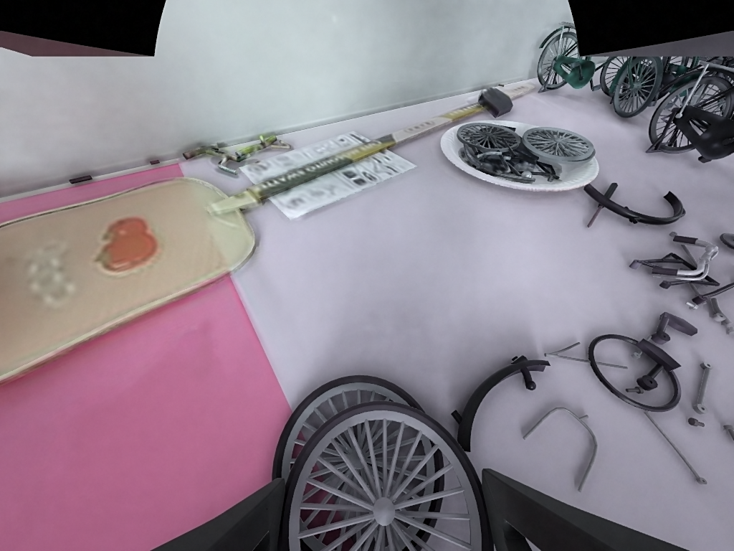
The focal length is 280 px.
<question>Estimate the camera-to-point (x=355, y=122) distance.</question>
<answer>34.7 centimetres or so.</answer>
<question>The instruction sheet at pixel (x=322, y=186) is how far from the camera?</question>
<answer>Approximately 24.8 centimetres.</answer>
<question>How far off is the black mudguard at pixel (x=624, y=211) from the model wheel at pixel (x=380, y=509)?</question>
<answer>About 26.8 centimetres.</answer>
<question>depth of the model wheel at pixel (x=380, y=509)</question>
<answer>That's 9.0 centimetres.</answer>
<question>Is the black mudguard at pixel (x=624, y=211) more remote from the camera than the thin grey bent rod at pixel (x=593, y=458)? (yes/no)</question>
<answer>yes</answer>
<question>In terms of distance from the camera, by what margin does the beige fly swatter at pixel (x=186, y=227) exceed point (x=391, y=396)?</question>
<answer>Just about 7.8 centimetres.</answer>
